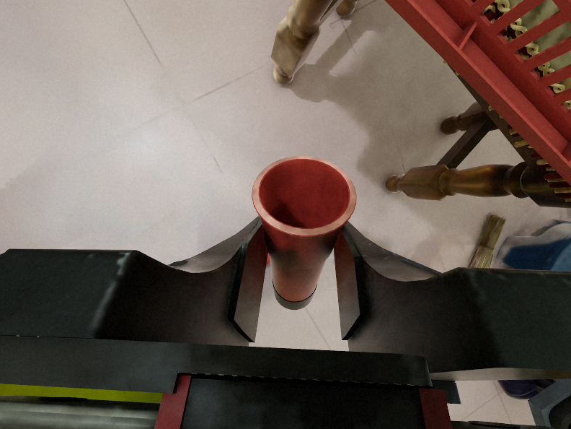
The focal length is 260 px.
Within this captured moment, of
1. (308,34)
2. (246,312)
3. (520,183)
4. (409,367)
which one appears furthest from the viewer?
(308,34)

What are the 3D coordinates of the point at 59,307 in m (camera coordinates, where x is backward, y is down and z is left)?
(-0.032, 0.012, 0.028)

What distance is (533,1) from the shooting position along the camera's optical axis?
13.5cm

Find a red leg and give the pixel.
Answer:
(307,227)

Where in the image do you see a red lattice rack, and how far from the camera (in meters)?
(467, 32), 0.156 meters

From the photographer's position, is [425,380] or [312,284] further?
[312,284]

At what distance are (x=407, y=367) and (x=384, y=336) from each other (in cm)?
4.2

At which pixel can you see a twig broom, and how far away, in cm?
[488, 239], 78.1 cm

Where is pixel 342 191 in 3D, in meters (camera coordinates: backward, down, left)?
(-0.121, -0.010, -0.027)

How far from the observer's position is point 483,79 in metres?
0.16

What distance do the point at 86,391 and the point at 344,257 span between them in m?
0.64

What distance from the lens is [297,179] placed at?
0.14 m

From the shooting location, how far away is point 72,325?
3.0 centimetres

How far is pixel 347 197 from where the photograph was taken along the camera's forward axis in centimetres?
11.4

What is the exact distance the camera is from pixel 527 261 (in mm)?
746

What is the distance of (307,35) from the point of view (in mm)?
448

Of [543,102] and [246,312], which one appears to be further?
[543,102]

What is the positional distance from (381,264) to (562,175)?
0.21m

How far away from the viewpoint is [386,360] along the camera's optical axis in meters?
0.03

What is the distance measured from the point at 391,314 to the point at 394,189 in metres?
0.71
